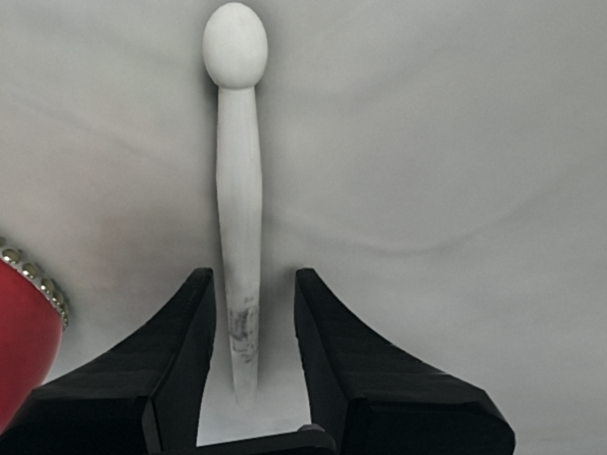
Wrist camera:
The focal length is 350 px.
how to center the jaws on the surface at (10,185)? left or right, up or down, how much 10.7 centimetres left and 2.6 centimetres up.
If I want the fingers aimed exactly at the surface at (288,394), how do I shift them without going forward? Correction is 2.1 centimetres right and 11.8 centimetres down.
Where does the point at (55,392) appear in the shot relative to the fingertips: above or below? In the shot, the point at (55,392) is below the fingertips.
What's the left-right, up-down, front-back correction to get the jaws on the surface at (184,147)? 2.2 centimetres left, 5.1 centimetres up and 0.7 centimetres forward in the gripper frame.
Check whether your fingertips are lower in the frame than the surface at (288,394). Nope.
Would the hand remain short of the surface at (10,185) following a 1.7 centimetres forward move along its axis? yep
